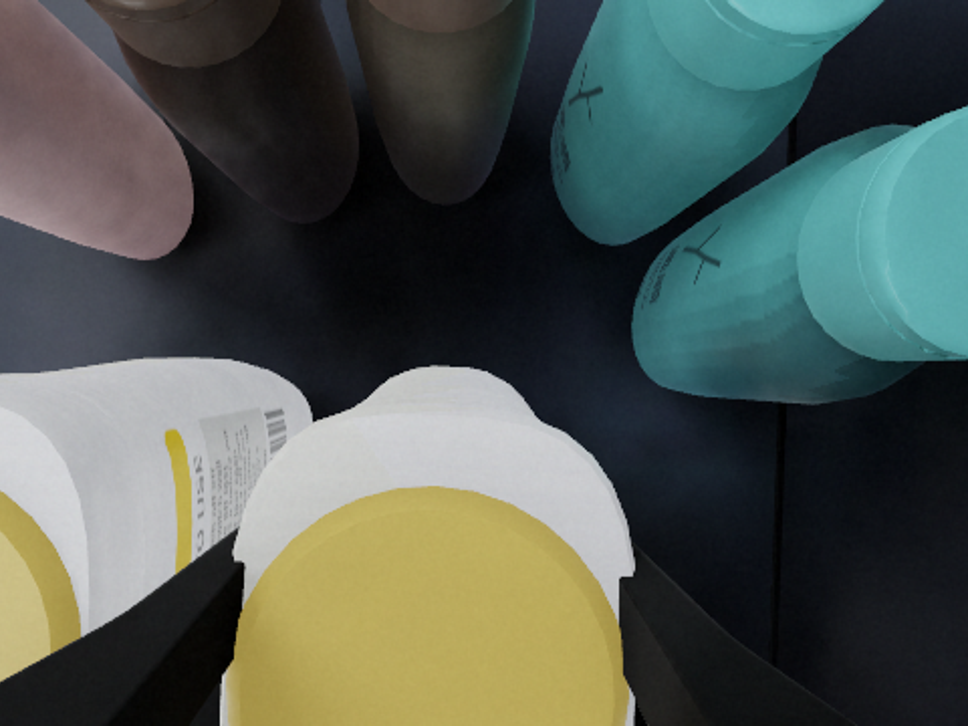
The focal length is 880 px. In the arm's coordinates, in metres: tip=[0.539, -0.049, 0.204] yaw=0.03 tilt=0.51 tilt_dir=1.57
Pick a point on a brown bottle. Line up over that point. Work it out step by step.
Brown bottle: pixel (301, 101)
Going straight down, the gripper lands at: (441, 437)
Offset right in the picture ≈ -0.034 m
Offset up in the picture ≈ 0.084 m
Picture right, in the arm's axes = (cos(yaw), sin(yaw)) = (cos(0.03), sin(0.03)) = (1.000, 0.030)
Picture up, in the arm's axes = (-sin(yaw), cos(yaw)) = (-0.030, 1.000)
Move = offset right * picture right + offset up * picture up = -0.034 * (1.000, 0.030) + 0.084 * (-0.030, 1.000) = (-0.037, 0.083) m
New position = tip + move = (0.539, -0.049) + (-0.037, 0.083) = (0.502, 0.034) m
Distance to move = sqrt((-0.037)^2 + 0.083^2) = 0.091 m
Lined up already (within 0.02 m)? 0.091 >= 0.02, so no
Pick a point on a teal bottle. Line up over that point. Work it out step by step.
Teal bottle: pixel (620, 126)
Going straight down, the gripper lands at: (441, 437)
Offset right in the picture ≈ 0.040 m
Offset up in the picture ≈ 0.083 m
Picture right, in the arm's axes = (cos(yaw), sin(yaw)) = (cos(0.03), sin(0.03)) = (1.000, 0.030)
Picture up, in the arm's axes = (-sin(yaw), cos(yaw)) = (-0.030, 1.000)
Move = offset right * picture right + offset up * picture up = 0.040 * (1.000, 0.030) + 0.083 * (-0.030, 1.000) = (0.038, 0.084) m
New position = tip + move = (0.539, -0.049) + (0.038, 0.084) = (0.577, 0.035) m
Distance to move = sqrt(0.038^2 + 0.084^2) = 0.092 m
Lined up already (within 0.02 m)? 0.092 >= 0.02, so no
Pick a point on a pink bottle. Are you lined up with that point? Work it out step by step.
Pink bottle: pixel (87, 130)
Going straight down, the gripper lands at: (441, 437)
Offset right in the picture ≈ -0.087 m
Offset up in the picture ≈ 0.079 m
Picture right, in the arm's axes = (cos(yaw), sin(yaw)) = (cos(0.03), sin(0.03)) = (1.000, 0.030)
Picture up, in the arm's axes = (-sin(yaw), cos(yaw)) = (-0.030, 1.000)
Move = offset right * picture right + offset up * picture up = -0.087 * (1.000, 0.030) + 0.079 * (-0.030, 1.000) = (-0.089, 0.076) m
New position = tip + move = (0.539, -0.049) + (-0.089, 0.076) = (0.450, 0.027) m
Distance to move = sqrt((-0.089)^2 + 0.076^2) = 0.117 m
Lined up (within 0.02 m)? 0.117 >= 0.02, so no
